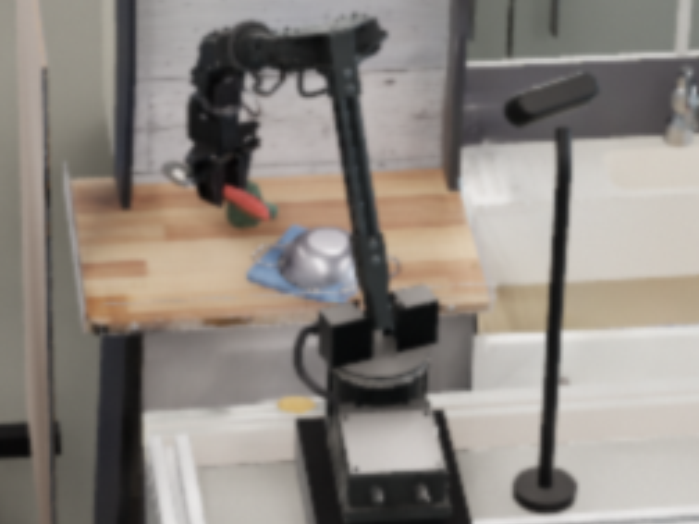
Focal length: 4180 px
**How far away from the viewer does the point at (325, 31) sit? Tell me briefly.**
Its depth is about 3.74 m.

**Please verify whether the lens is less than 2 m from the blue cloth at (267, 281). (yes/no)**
no

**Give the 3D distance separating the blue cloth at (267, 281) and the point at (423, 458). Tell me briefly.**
Roughly 0.41 m in a straight line.

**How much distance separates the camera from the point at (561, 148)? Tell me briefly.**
It's 3.70 m away.

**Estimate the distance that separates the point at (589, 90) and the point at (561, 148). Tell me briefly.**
approx 0.06 m

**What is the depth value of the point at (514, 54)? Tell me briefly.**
Approximately 4.88 m.

